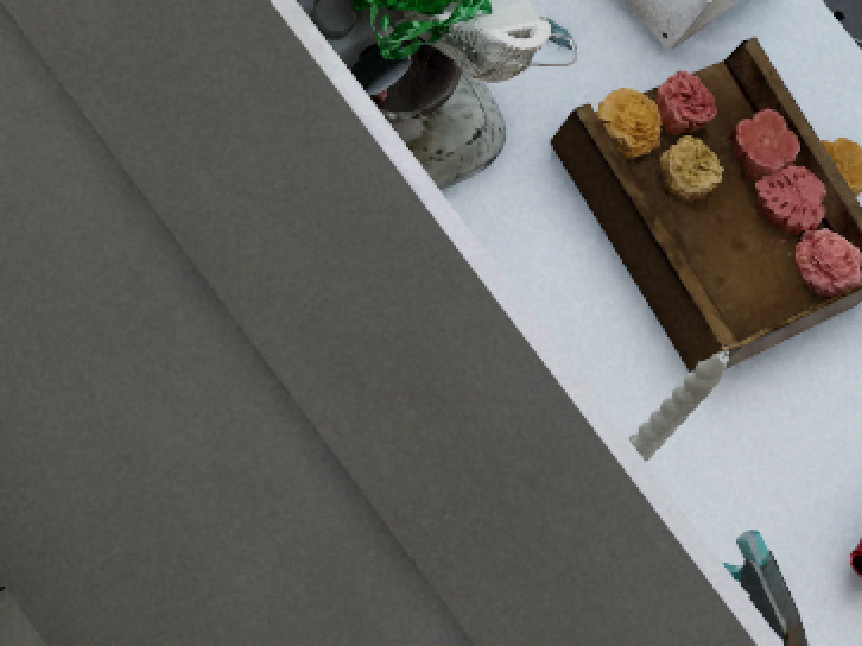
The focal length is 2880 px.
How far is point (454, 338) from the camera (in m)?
1.967
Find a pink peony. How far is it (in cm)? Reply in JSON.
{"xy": [837, 257], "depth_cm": 228.3}
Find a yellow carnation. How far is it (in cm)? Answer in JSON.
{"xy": [677, 169], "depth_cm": 226.7}
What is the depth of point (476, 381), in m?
1.972
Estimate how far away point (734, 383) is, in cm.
226.0
